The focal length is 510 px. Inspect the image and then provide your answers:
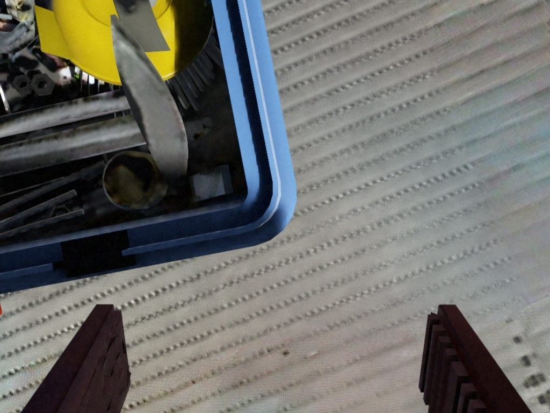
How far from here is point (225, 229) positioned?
0.180m

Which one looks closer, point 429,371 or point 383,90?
point 429,371

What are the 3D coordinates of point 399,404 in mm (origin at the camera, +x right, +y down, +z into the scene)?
(73, 115, 296)

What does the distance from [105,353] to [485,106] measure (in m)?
0.259

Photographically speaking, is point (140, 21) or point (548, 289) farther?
point (548, 289)

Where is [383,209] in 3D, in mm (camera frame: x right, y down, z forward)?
(63, 2, 295)

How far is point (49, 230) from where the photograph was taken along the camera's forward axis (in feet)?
0.896

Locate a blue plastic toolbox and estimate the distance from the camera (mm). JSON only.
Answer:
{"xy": [248, 108], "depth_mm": 180}

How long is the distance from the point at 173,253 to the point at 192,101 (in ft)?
0.335

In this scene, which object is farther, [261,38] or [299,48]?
[299,48]

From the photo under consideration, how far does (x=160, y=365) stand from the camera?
1.002 ft

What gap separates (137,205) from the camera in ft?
0.756

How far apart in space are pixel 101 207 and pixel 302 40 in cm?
14.8

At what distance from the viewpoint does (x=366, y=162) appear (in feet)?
0.970

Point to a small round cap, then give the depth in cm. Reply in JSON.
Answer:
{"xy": [130, 176], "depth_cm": 22.8}

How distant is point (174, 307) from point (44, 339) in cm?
8.3

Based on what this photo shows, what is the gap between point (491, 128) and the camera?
29.1 centimetres

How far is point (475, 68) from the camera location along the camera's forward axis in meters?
0.291

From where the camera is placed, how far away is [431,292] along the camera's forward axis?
0.966 feet
